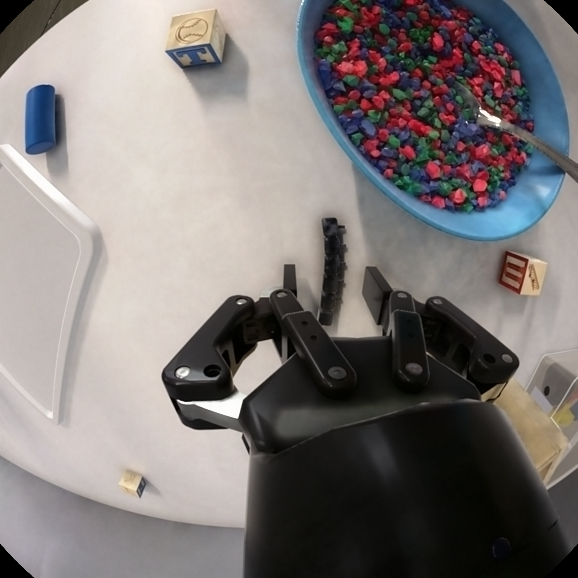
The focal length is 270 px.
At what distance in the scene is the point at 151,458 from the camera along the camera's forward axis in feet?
0.87

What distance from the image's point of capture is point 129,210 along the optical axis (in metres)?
0.16

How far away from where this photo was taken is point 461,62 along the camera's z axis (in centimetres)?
9.4

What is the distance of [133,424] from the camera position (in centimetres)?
24.2

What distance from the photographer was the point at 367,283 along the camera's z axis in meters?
0.16

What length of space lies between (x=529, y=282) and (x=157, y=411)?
362 mm

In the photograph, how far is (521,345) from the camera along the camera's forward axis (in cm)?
20.7

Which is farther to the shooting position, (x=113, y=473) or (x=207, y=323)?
(x=113, y=473)

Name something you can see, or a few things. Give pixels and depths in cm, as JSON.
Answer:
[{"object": "blue cylinder block", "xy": [38, 128], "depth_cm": 11.3}, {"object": "black segmented strip", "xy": [332, 271], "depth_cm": 17.0}, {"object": "spoon", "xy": [531, 140], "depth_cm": 8.9}, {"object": "wooden letter block", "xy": [527, 272], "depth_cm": 14.8}]

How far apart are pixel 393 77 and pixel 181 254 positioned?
0.17 m

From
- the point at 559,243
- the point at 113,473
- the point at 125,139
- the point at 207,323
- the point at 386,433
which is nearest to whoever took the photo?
the point at 386,433

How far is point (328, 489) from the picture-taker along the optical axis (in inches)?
1.31

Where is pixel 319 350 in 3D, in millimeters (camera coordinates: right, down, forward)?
(10, 20, 84)

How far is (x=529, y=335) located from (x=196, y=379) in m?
0.32

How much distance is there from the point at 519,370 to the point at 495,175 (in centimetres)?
24.6

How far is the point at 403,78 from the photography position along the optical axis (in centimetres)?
10.4

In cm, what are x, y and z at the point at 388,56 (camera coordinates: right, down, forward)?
(5.2, -12.2, 9.4)

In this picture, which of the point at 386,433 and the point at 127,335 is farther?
the point at 127,335
